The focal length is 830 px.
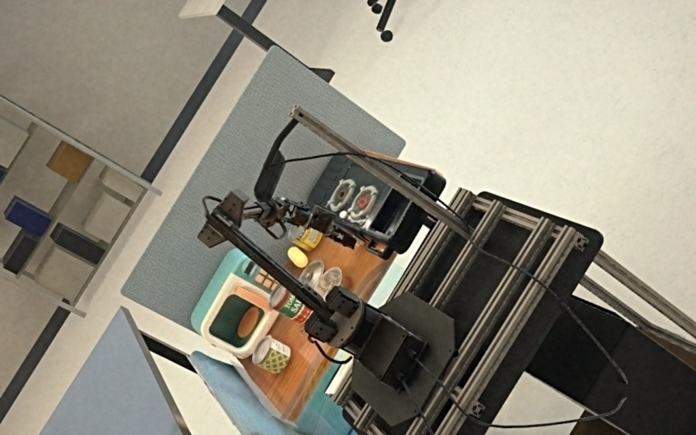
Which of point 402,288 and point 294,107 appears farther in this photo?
point 402,288

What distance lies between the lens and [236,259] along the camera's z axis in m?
1.882

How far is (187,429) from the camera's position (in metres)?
1.977

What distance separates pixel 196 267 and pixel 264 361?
12.88 inches

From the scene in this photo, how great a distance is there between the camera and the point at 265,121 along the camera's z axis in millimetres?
1962

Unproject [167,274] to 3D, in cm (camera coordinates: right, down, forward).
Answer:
(-41.7, 13.1, 192.8)

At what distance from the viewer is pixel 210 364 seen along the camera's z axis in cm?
184.7

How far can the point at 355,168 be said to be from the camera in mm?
1904

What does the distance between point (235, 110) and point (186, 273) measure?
396mm

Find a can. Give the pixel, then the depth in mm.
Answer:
(277, 358), 1761 mm

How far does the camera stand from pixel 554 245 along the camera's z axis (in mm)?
1271

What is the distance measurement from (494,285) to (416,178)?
1.106ft

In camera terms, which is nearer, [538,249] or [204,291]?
[538,249]

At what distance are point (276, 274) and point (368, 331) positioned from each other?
0.609 feet

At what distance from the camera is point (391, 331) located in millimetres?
1377

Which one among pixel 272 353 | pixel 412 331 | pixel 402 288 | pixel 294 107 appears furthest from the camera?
pixel 272 353

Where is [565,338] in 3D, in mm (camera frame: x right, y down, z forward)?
(389, 216, 1491)

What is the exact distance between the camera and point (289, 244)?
6.696 ft
